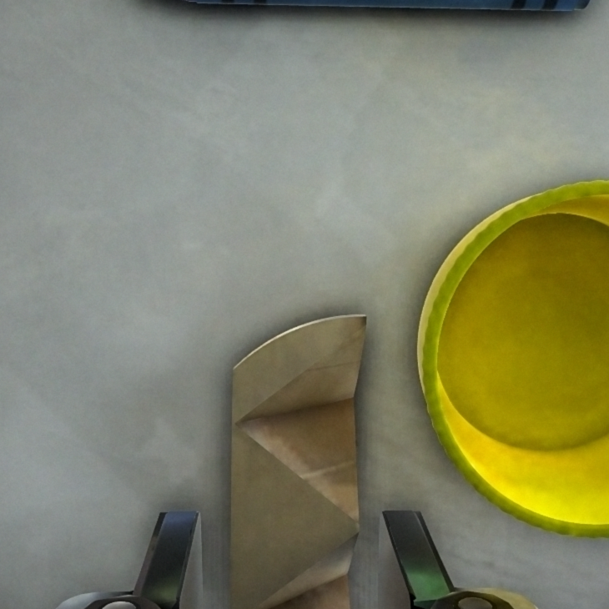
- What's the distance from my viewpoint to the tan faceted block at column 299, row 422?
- The distance from the camera to the tan faceted block at column 299, row 422 is 163 millimetres.
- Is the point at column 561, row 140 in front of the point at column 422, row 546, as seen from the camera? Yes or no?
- no
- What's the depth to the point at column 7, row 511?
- The estimated depth of the point at column 7, row 511 from the camera is 180 millimetres.
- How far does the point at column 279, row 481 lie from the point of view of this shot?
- Seen from the camera, the point at column 279, row 481 lies at a depth of 156 millimetres.
